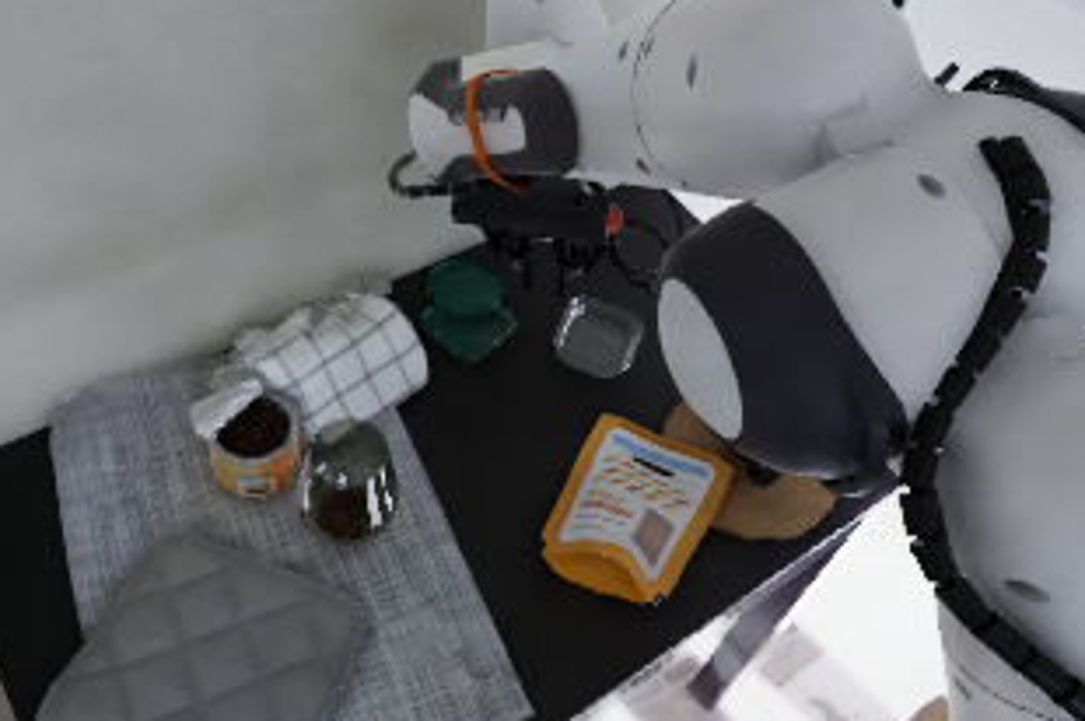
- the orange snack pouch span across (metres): 0.134
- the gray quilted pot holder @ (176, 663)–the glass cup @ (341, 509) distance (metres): 0.184
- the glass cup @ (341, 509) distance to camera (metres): 0.859
